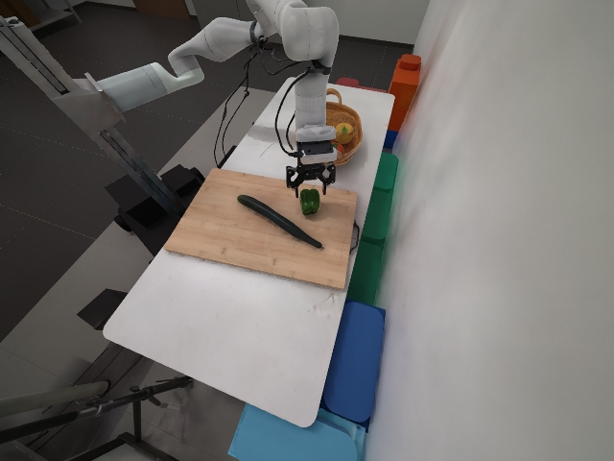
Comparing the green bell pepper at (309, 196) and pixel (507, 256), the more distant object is the green bell pepper at (309, 196).
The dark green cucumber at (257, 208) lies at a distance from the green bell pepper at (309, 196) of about 17 cm.
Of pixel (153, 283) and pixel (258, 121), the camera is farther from pixel (258, 121).
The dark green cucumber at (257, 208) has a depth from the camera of 68 cm.
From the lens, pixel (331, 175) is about 62 cm away.
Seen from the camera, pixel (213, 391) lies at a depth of 92 cm.
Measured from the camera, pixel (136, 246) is 126 cm away.
